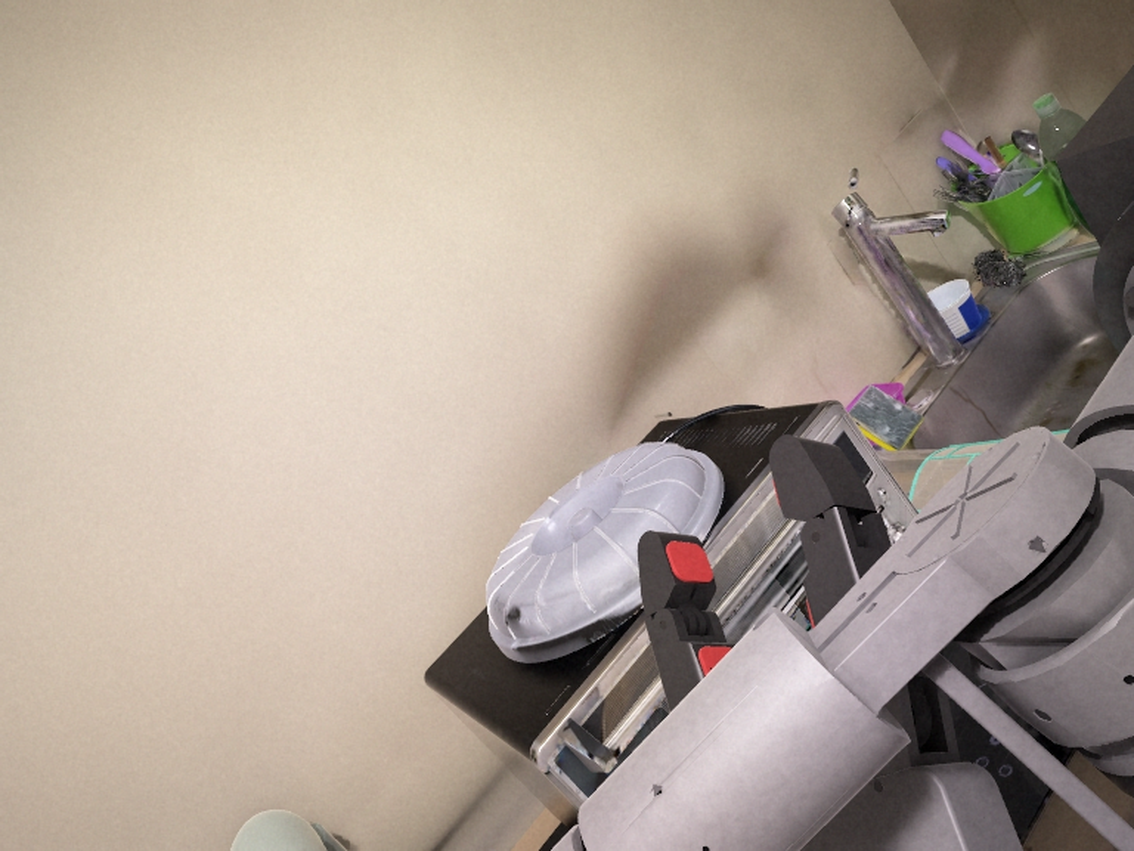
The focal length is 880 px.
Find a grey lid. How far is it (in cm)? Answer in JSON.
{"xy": [564, 593], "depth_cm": 81.3}
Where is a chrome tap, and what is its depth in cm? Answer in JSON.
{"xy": [935, 325], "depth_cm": 138.1}
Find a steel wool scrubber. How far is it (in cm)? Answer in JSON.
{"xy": [1000, 275], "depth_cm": 145.2}
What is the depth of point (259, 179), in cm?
102.7
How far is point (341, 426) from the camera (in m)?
1.055
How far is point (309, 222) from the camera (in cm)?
105.1
